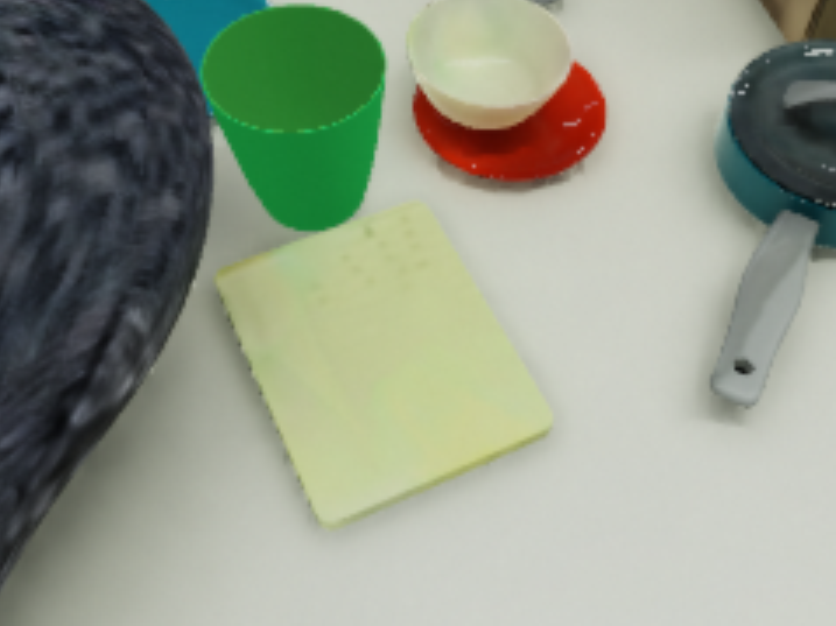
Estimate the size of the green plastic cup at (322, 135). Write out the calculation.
Actual span ≈ 9.5 cm
Endpoints: (265, 9), (356, 209)
Span in pixels = √((356 − 265)² + (209 − 9)²) = 220 px
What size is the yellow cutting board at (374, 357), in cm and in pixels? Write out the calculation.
Actual span ≈ 10.7 cm
Endpoints: (266, 405), (489, 308)
Span in pixels = √((489 − 266)² + (405 − 308)²) = 243 px
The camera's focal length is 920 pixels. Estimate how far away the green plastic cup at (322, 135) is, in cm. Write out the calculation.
Depth = focal length × actual span / span in pixels = 920 × 9.5 / 220 = 39.7 cm
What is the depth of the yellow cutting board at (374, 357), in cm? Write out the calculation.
Depth = focal length × actual span / span in pixels = 920 × 10.7 / 243 = 40.5 cm
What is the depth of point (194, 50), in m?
0.494
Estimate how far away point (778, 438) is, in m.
0.389
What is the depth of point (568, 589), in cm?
35.5
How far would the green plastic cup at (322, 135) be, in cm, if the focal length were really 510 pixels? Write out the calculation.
Depth = focal length × actual span / span in pixels = 510 × 9.5 / 220 = 22.0 cm
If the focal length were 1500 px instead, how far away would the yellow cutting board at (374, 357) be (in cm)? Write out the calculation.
Depth = focal length × actual span / span in pixels = 1500 × 10.7 / 243 = 66.0 cm
